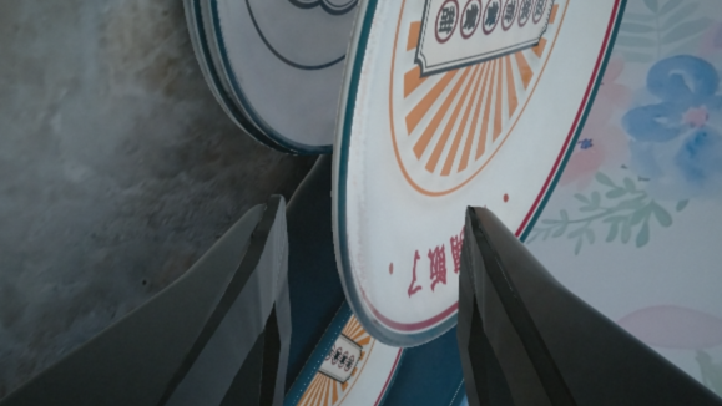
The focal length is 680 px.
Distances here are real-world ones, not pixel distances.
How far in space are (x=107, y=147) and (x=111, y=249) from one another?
42mm

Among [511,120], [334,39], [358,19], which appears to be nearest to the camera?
[358,19]

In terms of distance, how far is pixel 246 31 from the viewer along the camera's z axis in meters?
0.25

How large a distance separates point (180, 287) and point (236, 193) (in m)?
0.24

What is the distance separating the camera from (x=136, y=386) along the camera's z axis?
6.1 cm

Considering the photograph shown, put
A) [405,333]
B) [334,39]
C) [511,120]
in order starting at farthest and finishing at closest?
[334,39]
[511,120]
[405,333]

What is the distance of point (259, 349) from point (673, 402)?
0.07 metres

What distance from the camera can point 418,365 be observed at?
0.50 m

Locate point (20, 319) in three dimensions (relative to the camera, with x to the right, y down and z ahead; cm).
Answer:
(-11.9, 4.1, 24.2)

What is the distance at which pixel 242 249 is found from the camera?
0.10m

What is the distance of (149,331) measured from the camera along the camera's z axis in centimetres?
7.2

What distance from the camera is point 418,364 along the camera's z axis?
0.50m

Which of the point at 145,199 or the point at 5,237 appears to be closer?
the point at 5,237

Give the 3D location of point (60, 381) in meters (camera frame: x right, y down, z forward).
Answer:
(-0.027, 0.016, 0.063)

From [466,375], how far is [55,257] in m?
0.18

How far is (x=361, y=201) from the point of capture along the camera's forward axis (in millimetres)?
159

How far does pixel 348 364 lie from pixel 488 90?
0.919ft

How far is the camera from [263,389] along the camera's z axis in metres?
0.10

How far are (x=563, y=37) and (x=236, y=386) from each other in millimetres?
190

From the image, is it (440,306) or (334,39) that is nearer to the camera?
(440,306)

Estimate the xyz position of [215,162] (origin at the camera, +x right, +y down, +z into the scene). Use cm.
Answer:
(-6.3, -1.8, 29.7)

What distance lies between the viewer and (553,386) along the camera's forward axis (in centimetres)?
6.2

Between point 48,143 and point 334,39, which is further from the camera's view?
point 334,39
